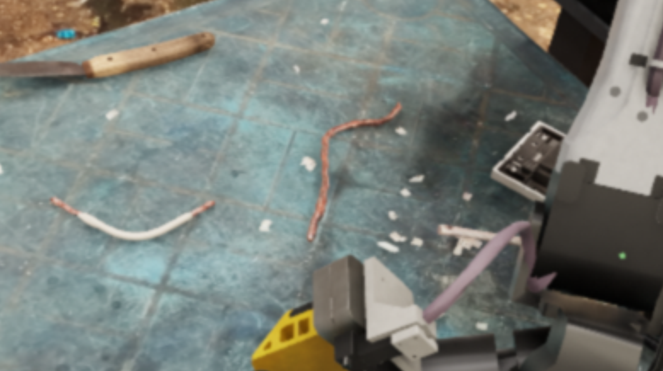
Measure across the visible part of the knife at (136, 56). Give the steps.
Real size ≈ 17.2 cm
Endpoints: (1, 76), (214, 45)
Size in the image = √((214 - 1)² + (76 - 45)²) = 215 px
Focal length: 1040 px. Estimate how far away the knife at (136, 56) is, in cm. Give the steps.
Depth = focal length · real size / size in the image = 1040 · 17.2 / 215 = 83.2 cm
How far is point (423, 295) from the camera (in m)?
0.70
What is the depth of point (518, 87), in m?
0.85
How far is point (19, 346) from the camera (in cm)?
66.0
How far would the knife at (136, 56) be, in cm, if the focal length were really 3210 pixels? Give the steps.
Depth = focal length · real size / size in the image = 3210 · 17.2 / 215 = 256.8 cm
